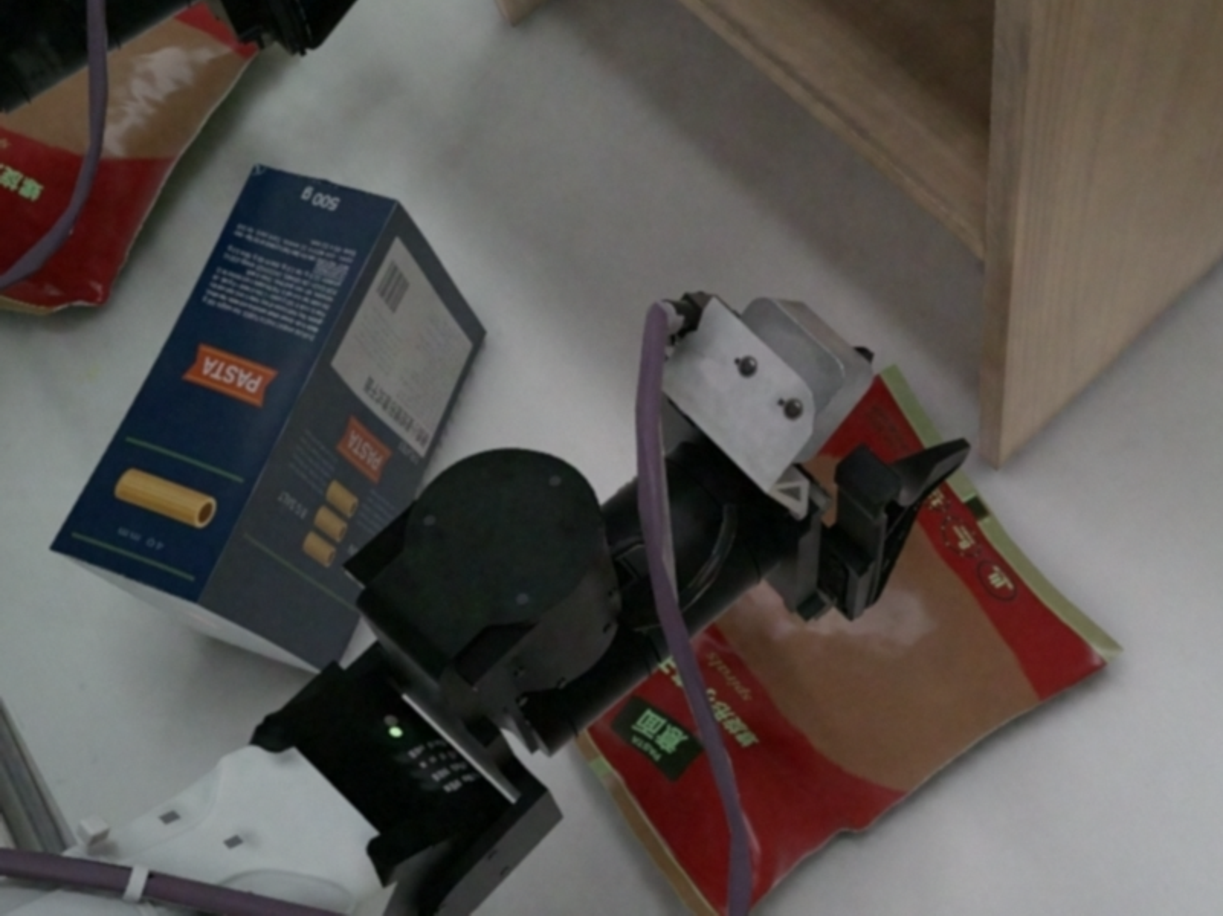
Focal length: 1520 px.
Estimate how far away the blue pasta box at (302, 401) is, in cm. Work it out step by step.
True size ≈ 20.7 cm
Opposite edges: (184, 623), (406, 210)
Apparent size = √((406 − 184)² + (623 − 210)²) = 469 px
Distance from the camera = focal length × true size ÷ apparent size = 1520 × 20.7 ÷ 469 = 67.1 cm
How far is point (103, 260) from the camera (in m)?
0.831
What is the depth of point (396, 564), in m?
0.434
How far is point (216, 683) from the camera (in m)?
0.753
